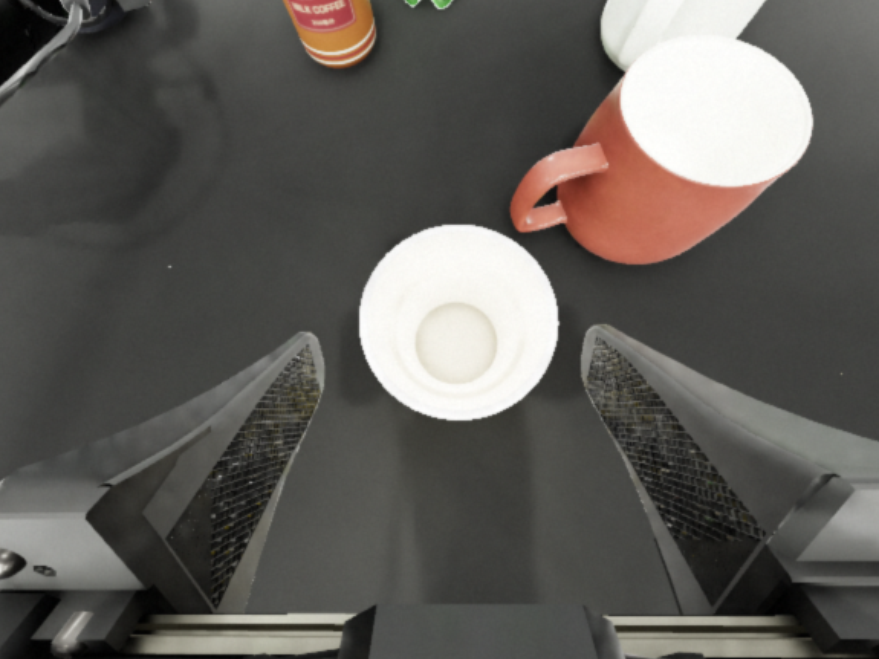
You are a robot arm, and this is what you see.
For alignment with the red mug located at <733, 112>, how should the TCP move across and up or down in its own frame?
146 mm to the right, 76 mm up
For alignment with the spot at pixel <424, 123>, how should the TCP move across and up or down in its own frame?
20 mm to the left, 72 mm up
For alignment with the spot at pixel <94, 5>, how should the TCP move across and up or down in its own frame?
281 mm to the left, 155 mm up
Is the gripper's aim off the paper cup located at <453, 309> by no more than 14 mm? Yes or no?
no
Is the paper cup located at <453, 309> still farther away than 38 mm along the line the tool tip is pointing? Yes or no?
yes
